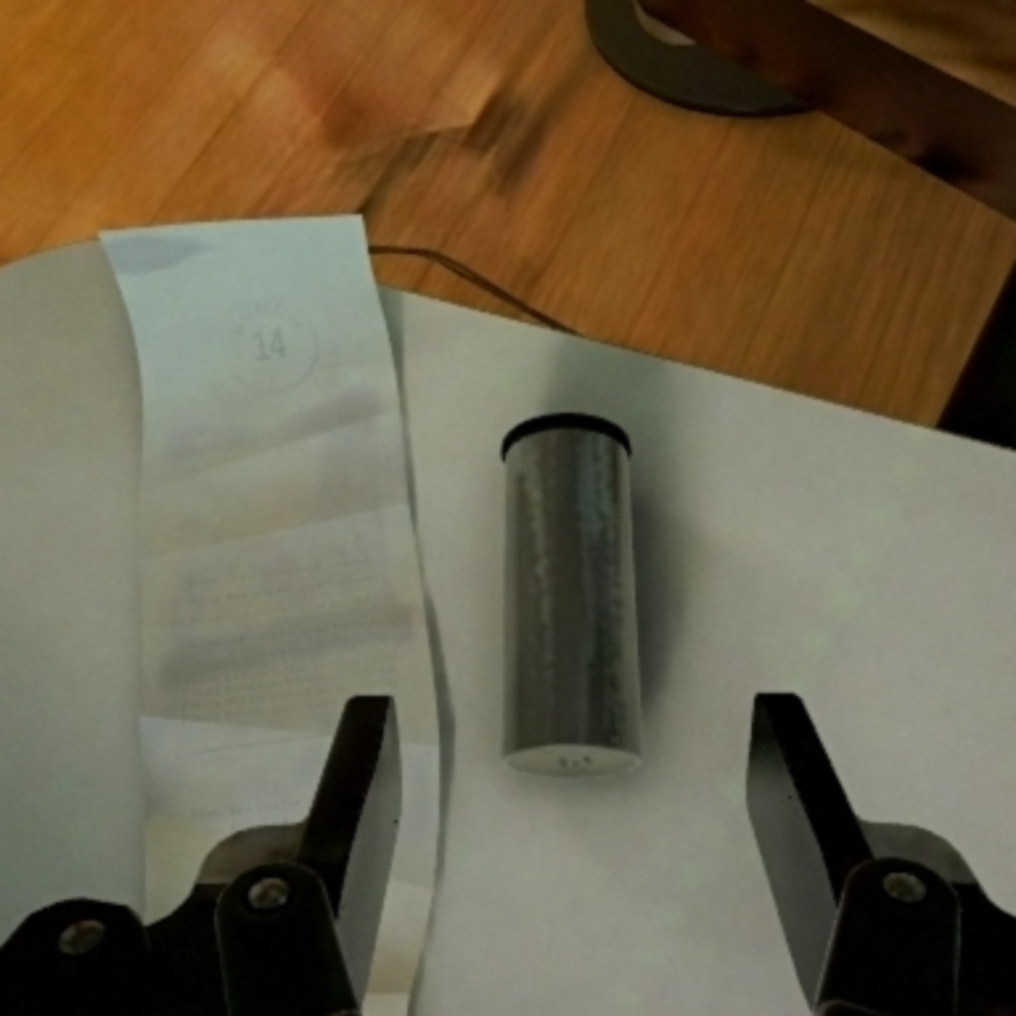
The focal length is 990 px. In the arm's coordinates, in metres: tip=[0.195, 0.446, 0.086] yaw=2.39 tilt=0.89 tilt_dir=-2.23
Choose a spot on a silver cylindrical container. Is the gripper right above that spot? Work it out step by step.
Silver cylindrical container: pixel (549, 543)
Where the gripper would land: (604, 822)
Gap right in the picture: about -0.008 m
Gap up in the picture: about 0.057 m
Picture right, in the arm's axes = (cos(yaw), sin(yaw)) = (cos(2.39), sin(2.39)) = (-0.731, 0.683)
Picture up, in the arm's axes = (-sin(yaw), cos(yaw)) = (-0.683, -0.731)
Move = gap right * picture right + gap up * picture up = -0.008 * (-0.731, 0.683) + 0.057 * (-0.683, -0.731) = (-0.033, -0.047) m
Target = tip + move = (0.195, 0.446) + (-0.033, -0.047) = (0.162, 0.399) m
Length of the move = sqrt((-0.033)^2 + (-0.047)^2) = 0.057 m
Lined up (within 0.02 m)? 0.057 >= 0.02, so no
